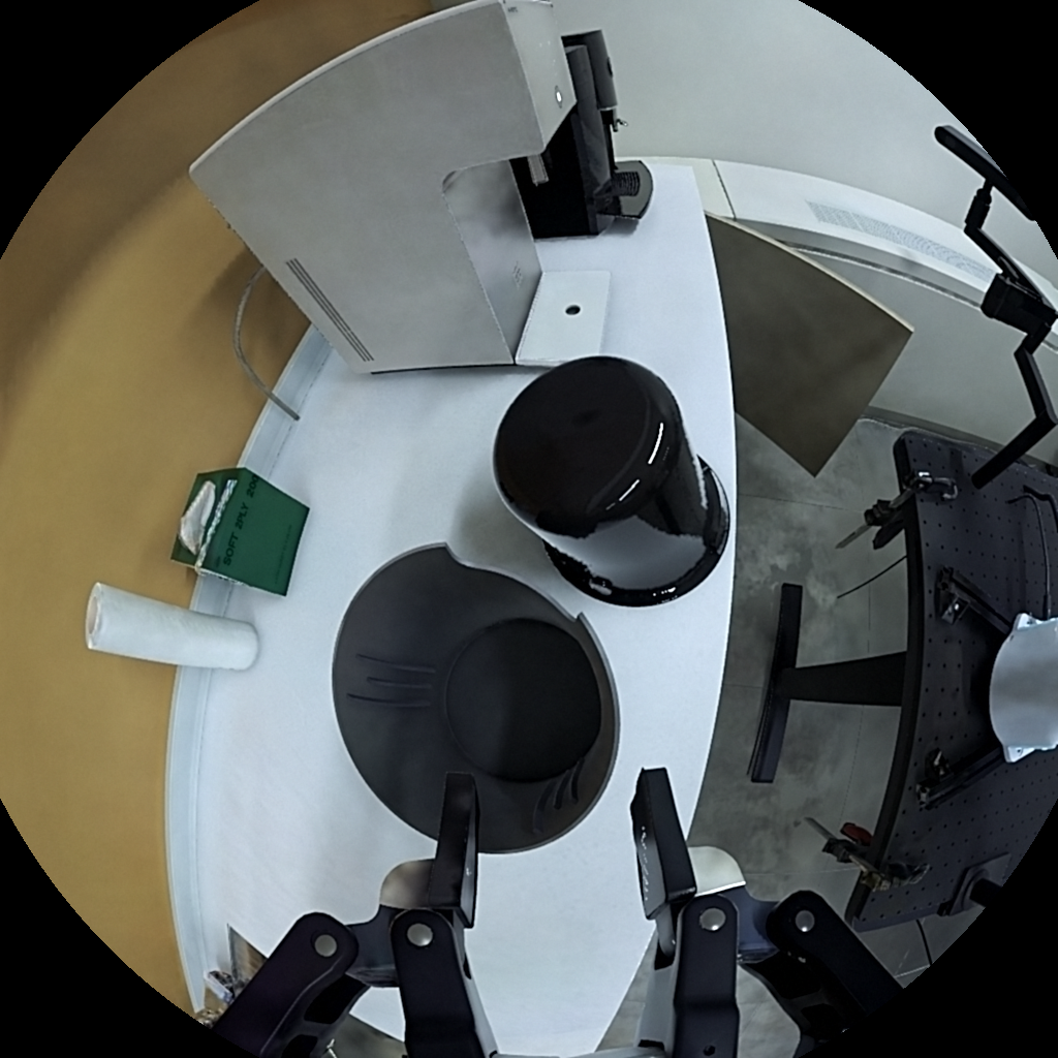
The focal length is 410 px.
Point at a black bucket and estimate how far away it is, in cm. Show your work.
Location: (636, 529)
Opposite edges: (531, 528), (692, 441)
Apparent span = √((692 - 531)² + (528 - 441)²) = 183 px
Physical span ≈ 11.3 cm
Depth = focal length × physical span / apparent span = 410 × 11.3 / 183 = 25.3 cm
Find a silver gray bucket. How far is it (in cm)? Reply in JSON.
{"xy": [419, 659], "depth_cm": 29.4}
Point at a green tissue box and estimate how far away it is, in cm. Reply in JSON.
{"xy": [271, 532], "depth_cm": 40.1}
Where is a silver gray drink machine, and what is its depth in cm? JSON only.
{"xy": [449, 262], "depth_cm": 31.0}
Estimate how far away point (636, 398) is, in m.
0.225
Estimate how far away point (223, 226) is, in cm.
33.9
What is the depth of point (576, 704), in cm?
31.0
